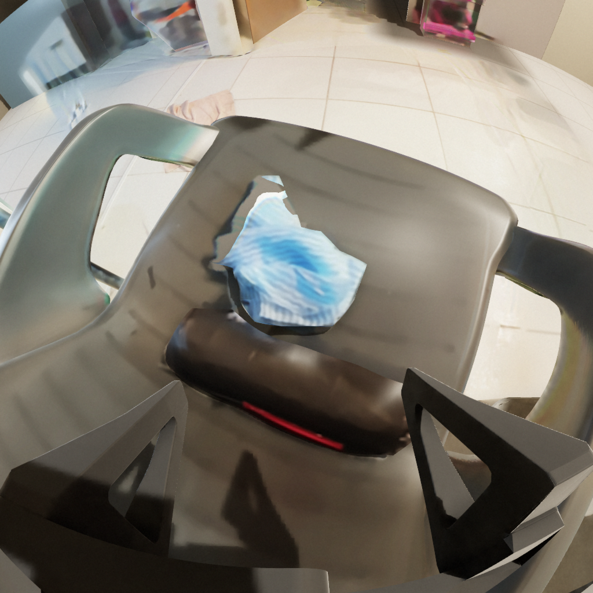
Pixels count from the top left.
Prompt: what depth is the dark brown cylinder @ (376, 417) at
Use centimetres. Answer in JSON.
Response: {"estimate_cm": 22.6}

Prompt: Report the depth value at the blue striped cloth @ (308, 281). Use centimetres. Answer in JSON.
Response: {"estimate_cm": 26.6}

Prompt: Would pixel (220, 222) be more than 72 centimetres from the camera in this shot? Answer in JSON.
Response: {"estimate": false}

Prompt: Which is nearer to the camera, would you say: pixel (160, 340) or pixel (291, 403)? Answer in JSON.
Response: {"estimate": "pixel (291, 403)"}

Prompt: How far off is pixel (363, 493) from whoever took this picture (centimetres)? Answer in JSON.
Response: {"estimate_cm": 21.0}

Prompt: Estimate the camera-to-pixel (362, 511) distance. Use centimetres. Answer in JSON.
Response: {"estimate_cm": 19.5}

